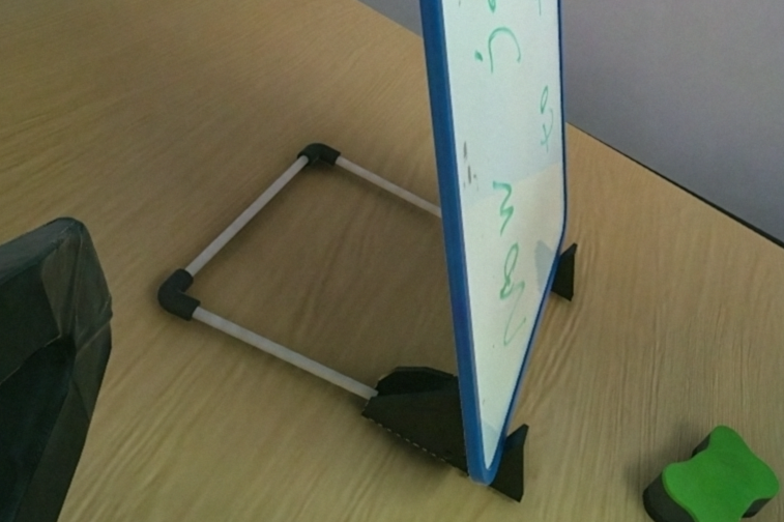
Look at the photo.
1. Would you need to slide right to line up with the whiteboard stand at (430, 397)? Yes or no?
No
2. How much more must the gripper move forward for its fingers to be level with the whiteboard stand at (430, 397)? (Unit: mm) Number only.
132
3. Pixel (616, 398) is to the right of the end effector, true? Yes or no?
Yes
4. How big is the sideways gap from the hand to the whiteboard at (499, 193), and which way? (Unit: mm) Number only. Count right as positive.
+3
5. Measure how far the green eraser at (714, 510) is from the gripper's fingertips. (Unit: mm) Number only.
314
6. lateral delta fingertips to pixel (148, 484)
(Unit: mm) Number only. Count right as positive.
-117
7. Is pixel (518, 383) right of the gripper or left of it?
right
